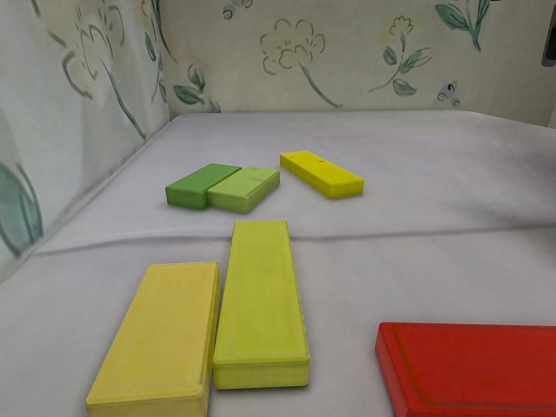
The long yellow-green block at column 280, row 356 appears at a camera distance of 9.2 centimeters.
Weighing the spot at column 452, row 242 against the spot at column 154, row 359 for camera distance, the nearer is the spot at column 154, row 359.
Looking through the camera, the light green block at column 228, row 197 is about 20.4 centimeters away.
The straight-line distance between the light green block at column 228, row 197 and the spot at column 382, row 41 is 56.0 centimeters.
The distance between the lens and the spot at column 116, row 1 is 28.0 centimeters.
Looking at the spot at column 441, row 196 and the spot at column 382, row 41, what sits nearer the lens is the spot at column 441, row 196.
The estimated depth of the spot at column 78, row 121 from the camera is 20.9 centimeters.
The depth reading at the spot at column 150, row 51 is 42.0 centimeters.
